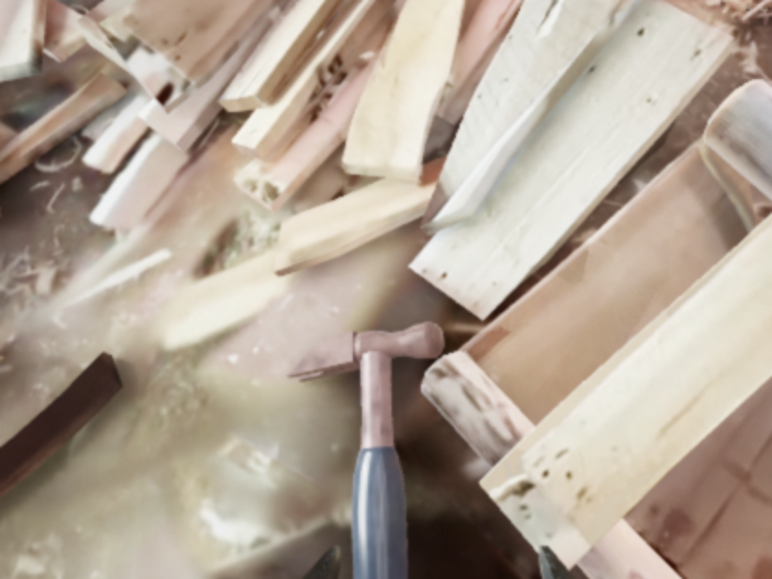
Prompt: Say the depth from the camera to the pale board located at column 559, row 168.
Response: 32.4 cm

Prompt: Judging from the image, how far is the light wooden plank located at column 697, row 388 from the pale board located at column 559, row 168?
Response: 17.4 cm

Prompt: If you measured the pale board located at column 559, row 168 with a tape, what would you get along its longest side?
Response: 24.4 cm

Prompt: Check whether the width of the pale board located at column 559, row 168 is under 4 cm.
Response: No

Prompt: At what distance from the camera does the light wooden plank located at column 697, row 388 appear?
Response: 23.8 cm

